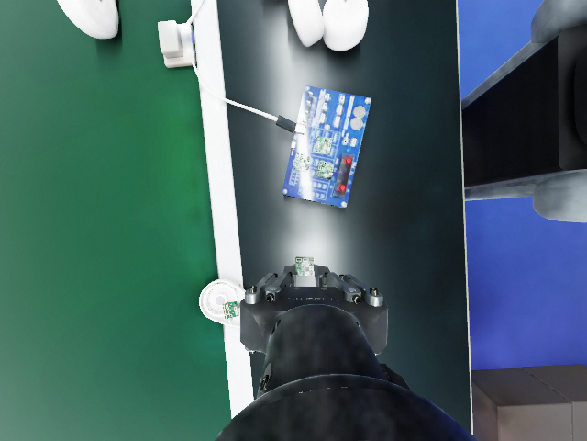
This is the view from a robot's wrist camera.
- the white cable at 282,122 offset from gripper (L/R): Left 3.1 cm
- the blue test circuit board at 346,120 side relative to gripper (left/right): Right
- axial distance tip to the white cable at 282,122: 3.9 cm
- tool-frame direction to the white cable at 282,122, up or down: Up
